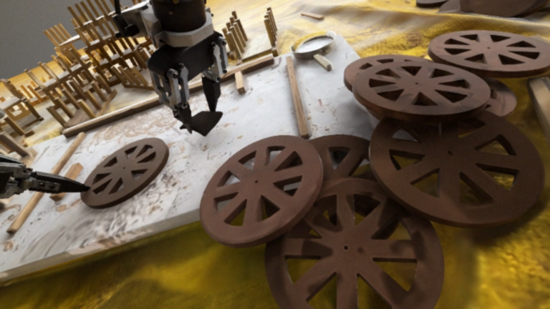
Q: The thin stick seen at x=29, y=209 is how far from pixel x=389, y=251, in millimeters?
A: 488 mm
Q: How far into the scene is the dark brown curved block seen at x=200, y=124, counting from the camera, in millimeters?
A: 392 mm
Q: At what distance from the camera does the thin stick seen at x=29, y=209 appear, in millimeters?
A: 418 mm
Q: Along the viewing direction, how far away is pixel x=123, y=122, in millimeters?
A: 552 mm
